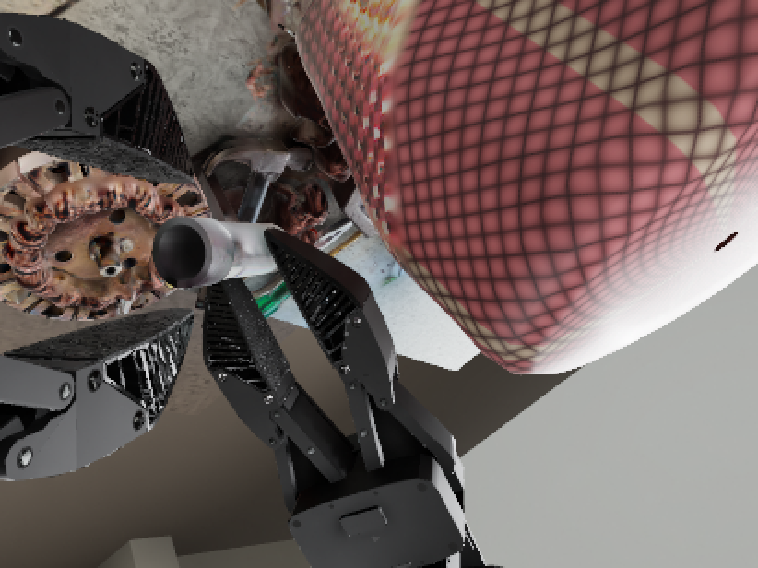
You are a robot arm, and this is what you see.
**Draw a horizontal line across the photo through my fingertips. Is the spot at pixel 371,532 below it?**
yes

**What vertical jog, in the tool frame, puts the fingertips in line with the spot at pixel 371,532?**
136 mm down

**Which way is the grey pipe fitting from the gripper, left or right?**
right

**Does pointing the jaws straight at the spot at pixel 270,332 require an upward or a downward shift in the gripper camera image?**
down

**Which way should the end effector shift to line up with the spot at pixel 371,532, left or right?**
right

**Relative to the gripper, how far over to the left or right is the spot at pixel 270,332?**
10 mm right

